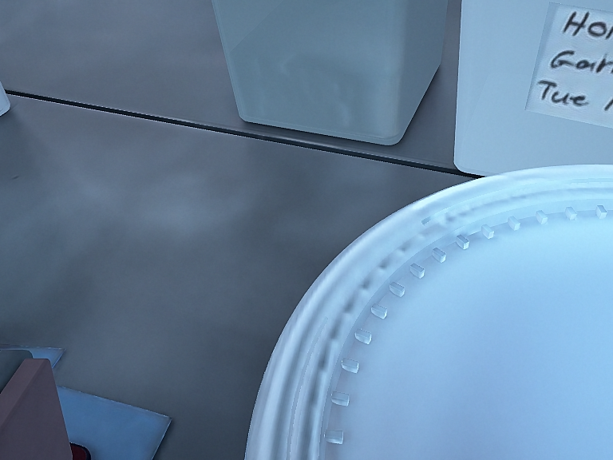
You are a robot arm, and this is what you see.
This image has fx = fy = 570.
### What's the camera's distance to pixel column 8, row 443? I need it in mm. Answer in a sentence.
I'd estimate 67mm.

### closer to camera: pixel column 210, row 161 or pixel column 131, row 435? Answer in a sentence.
That's pixel column 131, row 435.

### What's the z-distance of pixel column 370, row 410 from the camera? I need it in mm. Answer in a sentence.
I'd say 180mm.

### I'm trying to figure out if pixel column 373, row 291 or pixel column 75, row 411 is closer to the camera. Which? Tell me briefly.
Pixel column 373, row 291, by the look of it.

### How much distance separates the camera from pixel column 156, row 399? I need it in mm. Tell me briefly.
About 447mm from the camera.

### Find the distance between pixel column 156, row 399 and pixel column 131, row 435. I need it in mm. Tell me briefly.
Around 33mm.

